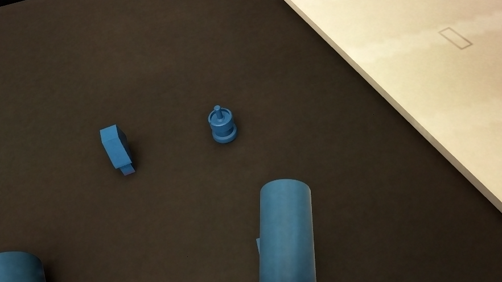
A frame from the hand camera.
> What's the depth to the small blue block located at (116, 136), in cm? Leave out the unit.
22.9
> how big is the small blue block located at (116, 136) lengthwise
(in cm) Leave out the unit.
2.9
